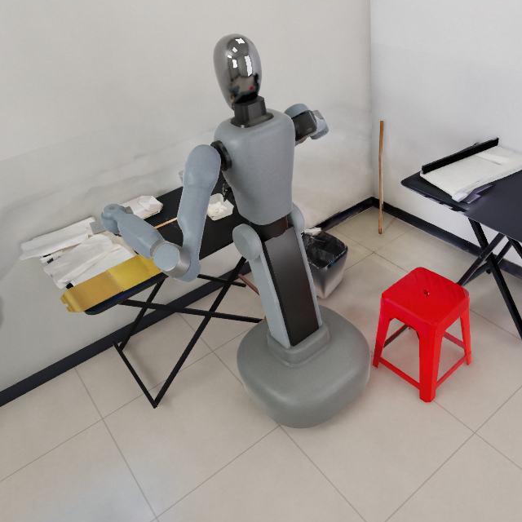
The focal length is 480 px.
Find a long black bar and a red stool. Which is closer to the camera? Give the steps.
Long black bar: at (470, 152), depth ≈ 244.0 cm
Red stool: at (428, 320), depth ≈ 197.2 cm
Comparison: 197.2 < 244.0
Closer to the camera: red stool
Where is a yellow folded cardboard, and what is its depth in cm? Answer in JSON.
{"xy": [84, 297], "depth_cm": 179.9}
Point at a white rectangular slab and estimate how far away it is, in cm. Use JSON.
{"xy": [462, 182], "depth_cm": 225.9}
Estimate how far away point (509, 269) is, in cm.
282.2
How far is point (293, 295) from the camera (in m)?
1.980
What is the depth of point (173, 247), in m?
1.429
